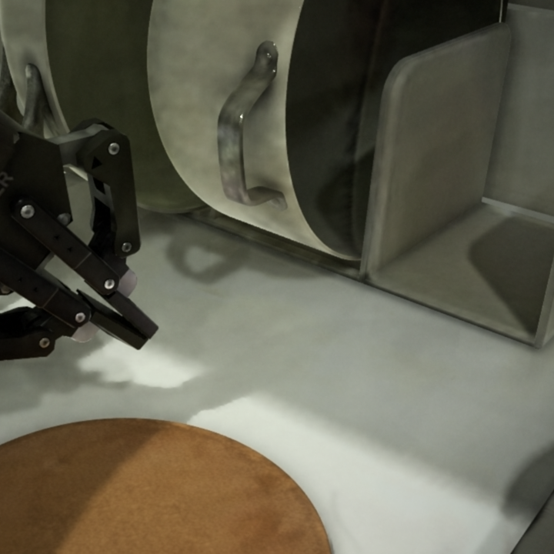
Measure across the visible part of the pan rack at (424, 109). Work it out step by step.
True span ≈ 19.7 cm
Edges: (383, 291), (482, 27)
Apparent span = sqrt((482 - 383)^2 + (291 - 27)^2) = 282 px
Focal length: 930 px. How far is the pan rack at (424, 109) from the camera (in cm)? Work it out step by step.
Depth = focal length * true span / apparent span = 930 * 19.7 / 282 = 65.0 cm
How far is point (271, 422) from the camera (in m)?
0.49
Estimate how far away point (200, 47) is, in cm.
53.5
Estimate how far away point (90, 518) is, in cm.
40.8
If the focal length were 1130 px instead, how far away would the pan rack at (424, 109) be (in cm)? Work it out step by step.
Depth = focal length * true span / apparent span = 1130 * 19.7 / 282 = 78.9 cm
